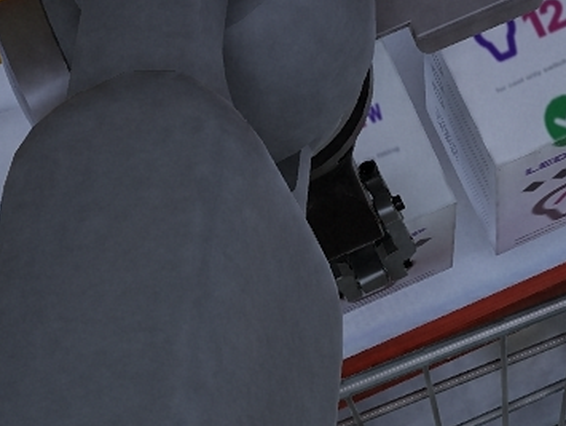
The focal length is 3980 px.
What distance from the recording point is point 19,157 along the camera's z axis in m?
1.068

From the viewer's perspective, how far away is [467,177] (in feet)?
4.959

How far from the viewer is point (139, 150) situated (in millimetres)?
1050

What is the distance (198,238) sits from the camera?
1.024 meters

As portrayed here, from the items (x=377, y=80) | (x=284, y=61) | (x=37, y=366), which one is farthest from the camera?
(x=377, y=80)

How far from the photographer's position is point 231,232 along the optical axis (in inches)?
40.58

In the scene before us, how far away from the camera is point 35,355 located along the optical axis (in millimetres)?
1016

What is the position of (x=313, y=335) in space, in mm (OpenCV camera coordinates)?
(8, 33, 1070)

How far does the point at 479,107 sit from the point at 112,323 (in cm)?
43.2

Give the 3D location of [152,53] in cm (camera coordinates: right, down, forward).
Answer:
(-3.5, -4.3, 108.0)

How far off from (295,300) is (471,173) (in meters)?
0.442

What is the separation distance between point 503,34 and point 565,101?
0.034 m

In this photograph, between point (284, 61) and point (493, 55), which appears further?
point (493, 55)

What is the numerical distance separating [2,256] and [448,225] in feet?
1.342

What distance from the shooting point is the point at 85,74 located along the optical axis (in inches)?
42.72

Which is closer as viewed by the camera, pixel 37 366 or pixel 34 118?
pixel 37 366

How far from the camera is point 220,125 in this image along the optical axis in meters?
1.050
